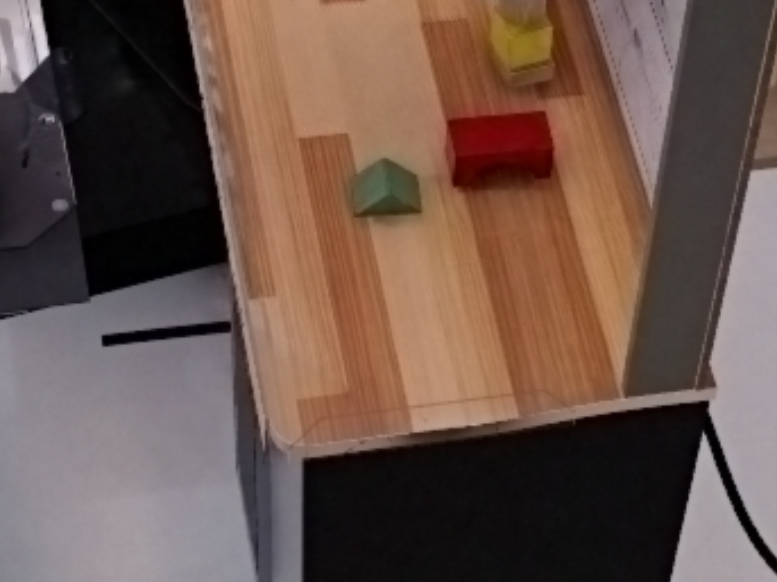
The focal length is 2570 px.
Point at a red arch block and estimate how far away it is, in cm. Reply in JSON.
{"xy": [474, 155], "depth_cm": 151.2}
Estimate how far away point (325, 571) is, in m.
1.519
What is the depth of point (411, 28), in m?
1.608
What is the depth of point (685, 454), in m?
1.511
